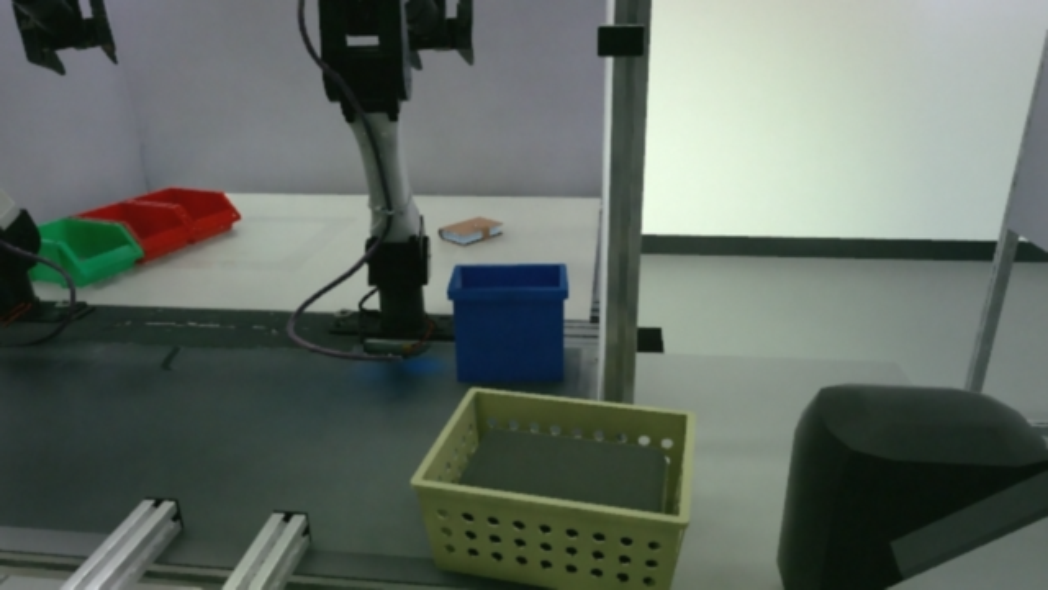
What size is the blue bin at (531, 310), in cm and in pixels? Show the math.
Real span ≈ 14.6 cm
Edge pixels: (507, 264), (507, 381)
Apparent span = 381 - 264 = 117 px
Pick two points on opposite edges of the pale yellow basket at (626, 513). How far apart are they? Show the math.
Real span ≈ 20.7 cm
Edge pixels: (412, 476), (689, 507)
Apparent span = √((689 - 412)² + (507 - 476)²) = 279 px
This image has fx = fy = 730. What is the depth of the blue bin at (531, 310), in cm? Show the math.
Distance from the camera = focal length · real span / apparent span = 730 · 14.6 / 117 = 91.1 cm
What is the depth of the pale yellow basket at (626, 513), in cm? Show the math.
Distance from the camera = focal length · real span / apparent span = 730 · 20.7 / 279 = 54.2 cm
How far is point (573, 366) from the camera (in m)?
0.927
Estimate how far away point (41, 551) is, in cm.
62.5
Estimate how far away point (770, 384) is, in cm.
87.9
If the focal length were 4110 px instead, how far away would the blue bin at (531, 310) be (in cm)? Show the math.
Distance from the camera = focal length · real span / apparent span = 4110 · 14.6 / 117 = 512.9 cm
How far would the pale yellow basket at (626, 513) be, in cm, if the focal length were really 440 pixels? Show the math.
Distance from the camera = focal length · real span / apparent span = 440 · 20.7 / 279 = 32.6 cm
